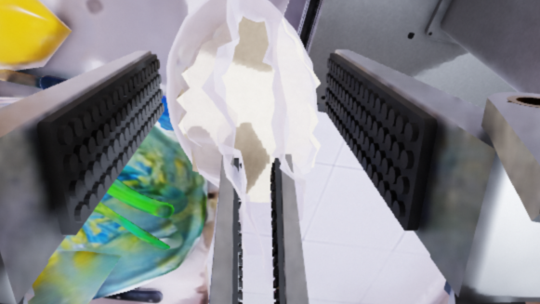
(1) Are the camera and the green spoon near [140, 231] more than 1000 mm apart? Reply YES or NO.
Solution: NO
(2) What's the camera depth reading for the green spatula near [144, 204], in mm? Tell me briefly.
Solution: 433 mm.
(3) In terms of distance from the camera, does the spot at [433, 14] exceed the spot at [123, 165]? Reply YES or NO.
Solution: YES
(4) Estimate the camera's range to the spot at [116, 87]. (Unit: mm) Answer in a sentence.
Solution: That's 84 mm.
